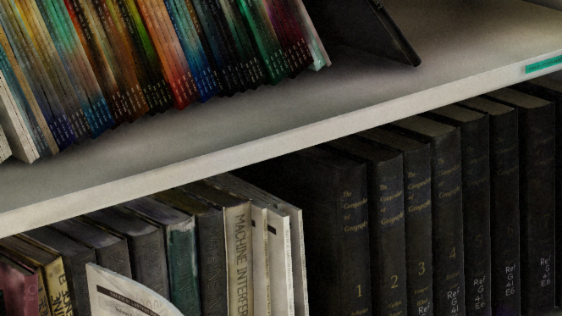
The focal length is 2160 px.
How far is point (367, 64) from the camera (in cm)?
249.5
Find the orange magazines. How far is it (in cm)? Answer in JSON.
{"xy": [173, 72], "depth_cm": 232.6}
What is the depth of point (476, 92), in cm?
246.3
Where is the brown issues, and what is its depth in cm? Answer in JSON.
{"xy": [121, 25], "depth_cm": 226.8}
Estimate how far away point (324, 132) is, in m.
2.323
